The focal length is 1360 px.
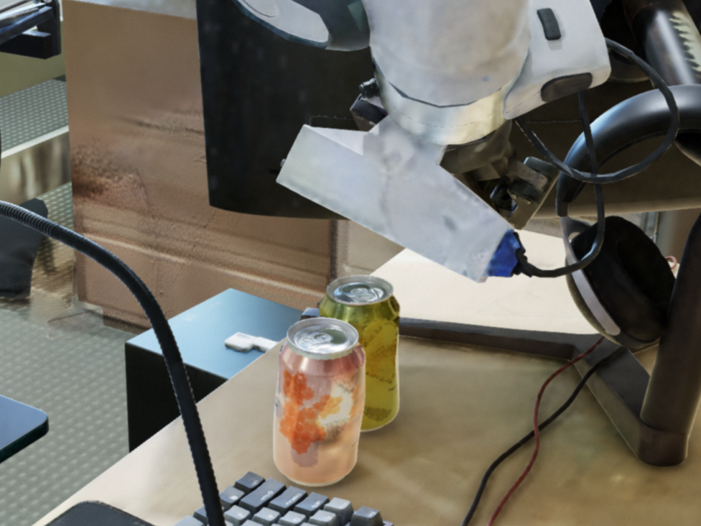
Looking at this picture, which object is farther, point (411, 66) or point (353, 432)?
point (353, 432)

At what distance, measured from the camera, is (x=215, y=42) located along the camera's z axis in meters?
1.18

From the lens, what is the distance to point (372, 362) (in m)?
1.09

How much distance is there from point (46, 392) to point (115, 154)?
50.6 centimetres

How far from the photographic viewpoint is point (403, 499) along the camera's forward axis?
103.5 cm

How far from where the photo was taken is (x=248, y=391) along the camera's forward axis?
1182mm

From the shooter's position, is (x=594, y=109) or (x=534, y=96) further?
(x=594, y=109)

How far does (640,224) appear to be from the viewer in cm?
213.8

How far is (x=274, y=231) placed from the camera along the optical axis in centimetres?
267.5

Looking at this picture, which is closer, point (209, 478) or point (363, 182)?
point (209, 478)

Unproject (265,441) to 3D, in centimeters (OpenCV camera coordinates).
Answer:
(-6.9, 14.5, 110.7)

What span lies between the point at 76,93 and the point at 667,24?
192.5cm

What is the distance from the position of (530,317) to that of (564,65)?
0.60 metres

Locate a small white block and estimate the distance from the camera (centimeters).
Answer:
(242, 345), 192.8 centimeters

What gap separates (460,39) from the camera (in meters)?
0.67

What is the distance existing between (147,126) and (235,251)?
309 millimetres

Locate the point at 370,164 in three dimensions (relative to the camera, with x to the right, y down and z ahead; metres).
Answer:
(0.011, -0.056, 0.770)

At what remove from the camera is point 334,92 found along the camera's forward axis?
116.1 centimetres
